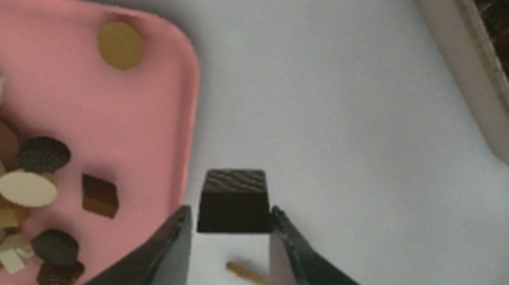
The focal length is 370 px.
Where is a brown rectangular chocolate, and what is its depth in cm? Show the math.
Position in the image: (93, 189)
Endpoints: (80, 190), (118, 203)
Size in the image = √((118 − 80)² + (203 − 190)²) = 40 px
True size ≈ 2.7 cm
Depth = focal length × true size ÷ size in the image = 370 × 2.7 ÷ 40 = 25.0 cm
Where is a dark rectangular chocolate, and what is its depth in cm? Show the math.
Position in the image: (240, 201)
Endpoints: (199, 201), (269, 201)
Size in the image = 269 − 199 = 70 px
True size ≈ 2.4 cm
Depth = focal length × true size ÷ size in the image = 370 × 2.4 ÷ 70 = 12.7 cm
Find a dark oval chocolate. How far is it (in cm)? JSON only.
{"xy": [51, 243], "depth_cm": 28.7}
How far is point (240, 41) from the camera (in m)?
0.233
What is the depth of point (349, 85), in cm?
24.5
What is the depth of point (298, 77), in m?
0.243
